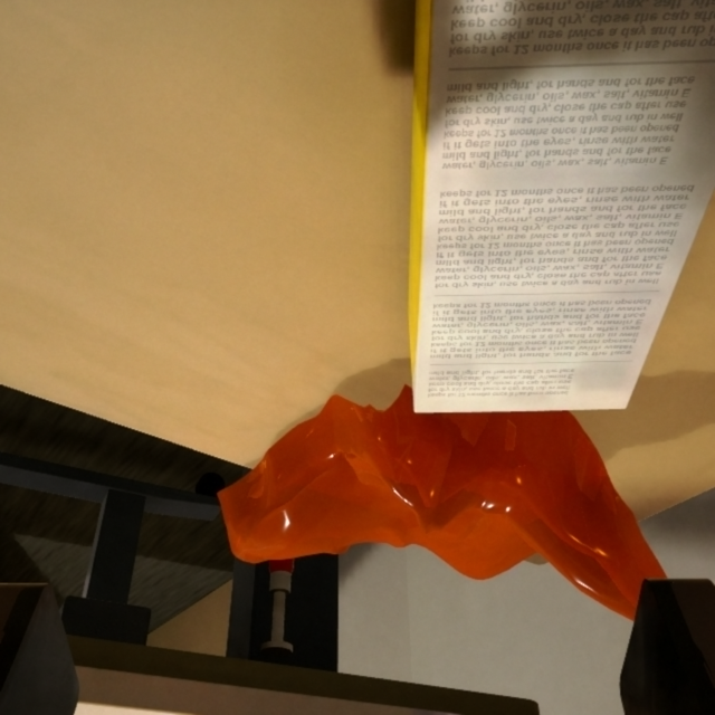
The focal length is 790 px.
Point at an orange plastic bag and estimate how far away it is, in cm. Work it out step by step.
Position in the image: (388, 458)
Edge pixels: (259, 463), (636, 520)
Apparent size = √((636 - 259)² + (520 - 463)²) = 381 px
True size ≈ 11.4 cm
Depth = focal length · true size / apparent size = 790 · 11.4 / 381 = 23.6 cm
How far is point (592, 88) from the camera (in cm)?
12.2
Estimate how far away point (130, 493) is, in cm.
168.2
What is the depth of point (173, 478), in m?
1.824
